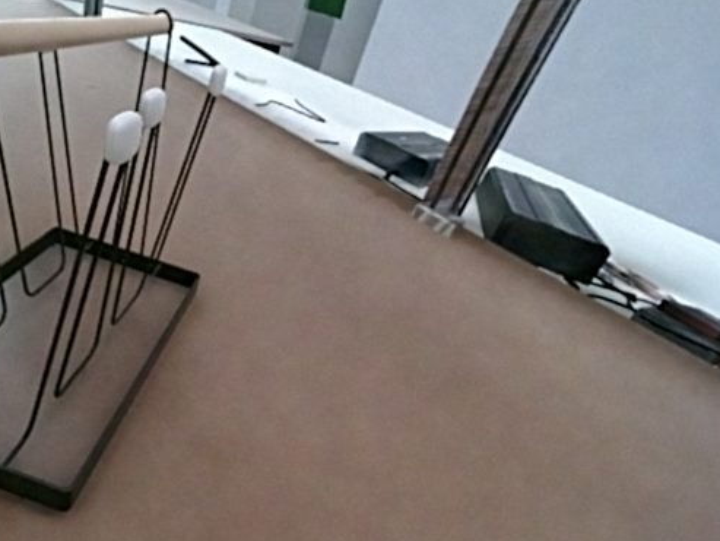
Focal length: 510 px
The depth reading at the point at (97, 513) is 202 mm.
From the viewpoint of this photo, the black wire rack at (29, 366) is 255 mm away.
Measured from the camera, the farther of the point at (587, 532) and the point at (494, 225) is the point at (494, 225).
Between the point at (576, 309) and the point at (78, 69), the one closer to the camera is the point at (576, 309).
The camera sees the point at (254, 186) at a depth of 666 mm.
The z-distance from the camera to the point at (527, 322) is 591 mm.
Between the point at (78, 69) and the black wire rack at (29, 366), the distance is 848 mm.
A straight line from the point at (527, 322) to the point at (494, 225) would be 210 mm long.
